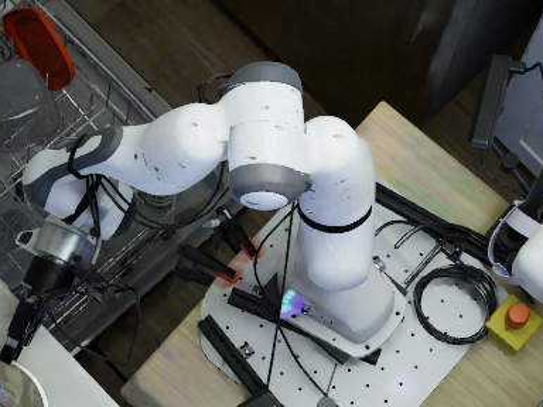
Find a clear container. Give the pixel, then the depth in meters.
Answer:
(16, 102), 4.441 meters

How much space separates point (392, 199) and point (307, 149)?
2.305 ft

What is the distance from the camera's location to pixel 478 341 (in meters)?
4.227

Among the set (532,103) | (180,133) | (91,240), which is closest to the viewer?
(180,133)

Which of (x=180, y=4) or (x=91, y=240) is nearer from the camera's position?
(x=91, y=240)

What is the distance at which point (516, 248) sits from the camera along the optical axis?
4.280m

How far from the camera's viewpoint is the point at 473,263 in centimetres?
426.0

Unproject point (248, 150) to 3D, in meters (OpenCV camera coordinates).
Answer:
(-0.033, -0.075, 3.540)

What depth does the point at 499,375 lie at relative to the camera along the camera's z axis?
13.810 feet

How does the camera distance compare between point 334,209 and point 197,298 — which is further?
point 197,298

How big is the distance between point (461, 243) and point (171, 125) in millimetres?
833

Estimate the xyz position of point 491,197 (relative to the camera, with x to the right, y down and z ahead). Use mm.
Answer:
(380, -11, 4319)

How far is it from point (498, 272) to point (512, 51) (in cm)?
119.8

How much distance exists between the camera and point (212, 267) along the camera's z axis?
420.3 centimetres

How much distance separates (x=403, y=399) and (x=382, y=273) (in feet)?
0.703

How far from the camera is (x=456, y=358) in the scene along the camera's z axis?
420.0 cm

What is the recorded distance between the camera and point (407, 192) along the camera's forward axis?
4.308m

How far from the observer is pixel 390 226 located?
4.270 m
